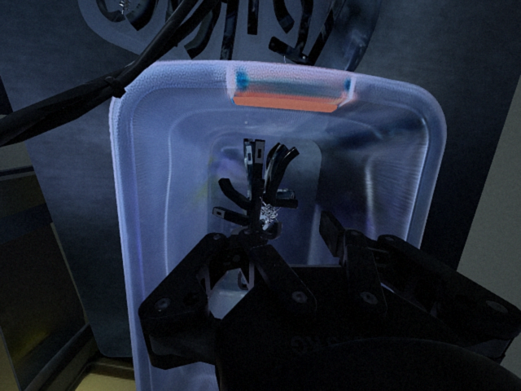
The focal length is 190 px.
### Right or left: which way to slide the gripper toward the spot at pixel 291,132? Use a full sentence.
Measured against the claw, the spot at pixel 291,132 lies right.

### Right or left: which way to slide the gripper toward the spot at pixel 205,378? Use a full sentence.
Measured against the claw, the spot at pixel 205,378 lies left.

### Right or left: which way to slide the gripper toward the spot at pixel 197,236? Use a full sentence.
Measured against the claw, the spot at pixel 197,236 lies left.

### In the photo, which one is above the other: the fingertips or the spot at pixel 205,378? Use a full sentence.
In the photo, the fingertips are above the spot at pixel 205,378.

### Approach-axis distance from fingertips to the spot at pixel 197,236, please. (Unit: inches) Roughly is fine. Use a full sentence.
The approach depth from the fingertips to the spot at pixel 197,236 is about 6 in.

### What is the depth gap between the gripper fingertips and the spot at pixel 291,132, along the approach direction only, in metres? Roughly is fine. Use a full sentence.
Looking down the gripper's axis, the fingertips are behind the spot at pixel 291,132 by 0.16 m.

